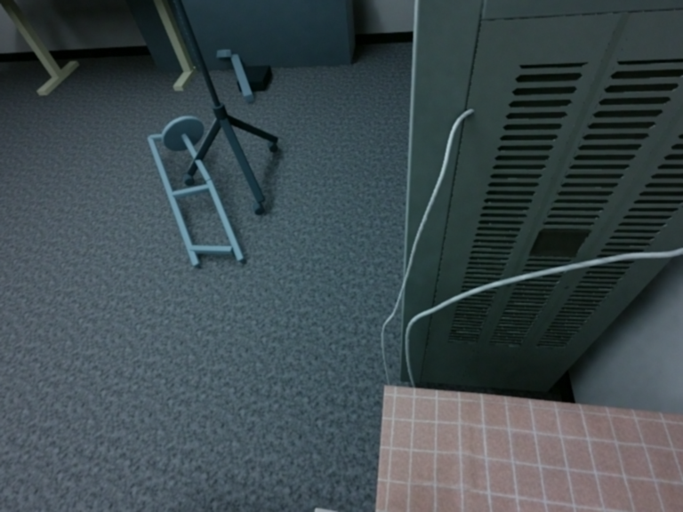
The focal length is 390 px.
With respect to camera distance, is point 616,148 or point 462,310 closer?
point 616,148

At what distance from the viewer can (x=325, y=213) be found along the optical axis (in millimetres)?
2008

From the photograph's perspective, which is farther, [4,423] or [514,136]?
[4,423]

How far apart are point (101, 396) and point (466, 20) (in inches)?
68.07

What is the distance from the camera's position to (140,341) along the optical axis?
1649 millimetres

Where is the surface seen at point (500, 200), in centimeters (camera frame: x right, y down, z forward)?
(27.3, -9.6, 66.6)

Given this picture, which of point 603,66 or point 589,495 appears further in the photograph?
point 589,495

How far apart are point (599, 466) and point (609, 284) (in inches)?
14.70

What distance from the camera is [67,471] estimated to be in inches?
53.40

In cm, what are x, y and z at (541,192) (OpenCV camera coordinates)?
(32.4, -10.3, 62.9)

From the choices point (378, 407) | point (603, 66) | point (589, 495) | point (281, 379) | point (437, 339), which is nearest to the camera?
point (603, 66)

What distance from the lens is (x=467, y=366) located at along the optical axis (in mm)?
1200

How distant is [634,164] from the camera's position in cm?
56.8

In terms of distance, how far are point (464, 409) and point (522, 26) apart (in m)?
0.558

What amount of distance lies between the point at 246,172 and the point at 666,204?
1688mm

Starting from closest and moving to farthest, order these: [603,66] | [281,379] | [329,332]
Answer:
1. [603,66]
2. [281,379]
3. [329,332]

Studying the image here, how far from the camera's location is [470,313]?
0.950m

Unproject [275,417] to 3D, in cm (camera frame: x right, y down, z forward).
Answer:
(-23.9, 58.3, 139.9)

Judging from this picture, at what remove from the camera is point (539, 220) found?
2.219ft

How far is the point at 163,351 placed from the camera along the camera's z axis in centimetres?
160.9

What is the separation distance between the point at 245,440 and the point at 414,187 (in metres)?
1.140

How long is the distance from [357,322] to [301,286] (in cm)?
31.7

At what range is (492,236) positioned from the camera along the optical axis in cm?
73.8
